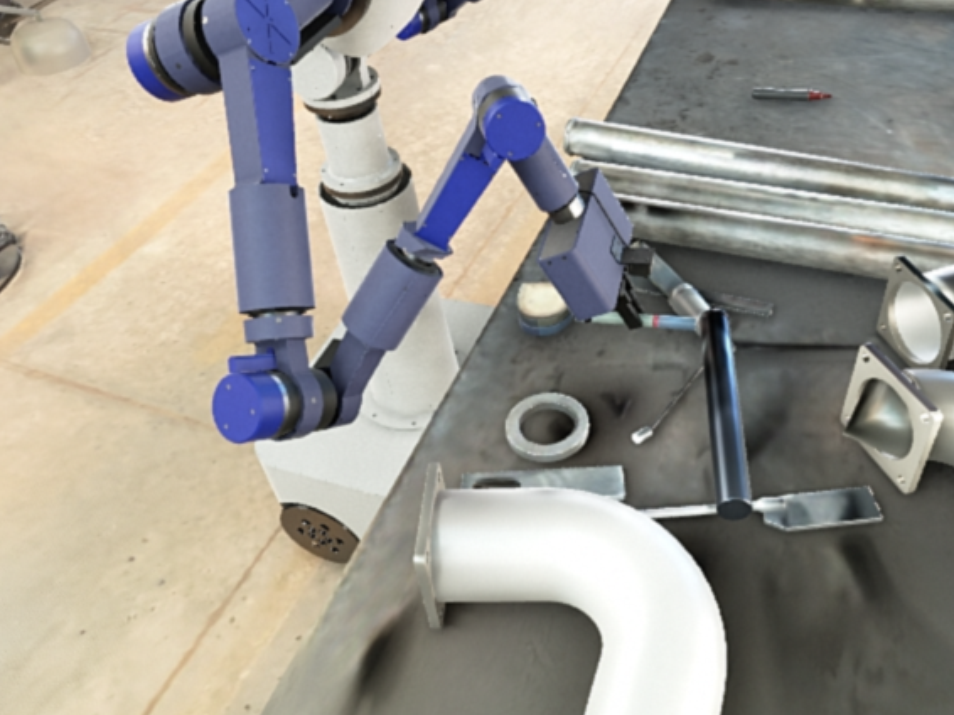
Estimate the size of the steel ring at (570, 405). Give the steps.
True size ≈ 8.7 cm
Edges: (505, 427), (588, 427)
Apparent size = 588 - 505 = 83 px
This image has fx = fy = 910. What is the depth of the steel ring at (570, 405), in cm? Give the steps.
Depth = focal length × true size / apparent size = 910 × 8.7 / 83 = 95.4 cm
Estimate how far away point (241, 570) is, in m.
1.954
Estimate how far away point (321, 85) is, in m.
1.329
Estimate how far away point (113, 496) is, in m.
2.135
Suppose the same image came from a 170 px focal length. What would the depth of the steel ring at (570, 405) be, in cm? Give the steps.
Depth = focal length × true size / apparent size = 170 × 8.7 / 83 = 17.8 cm
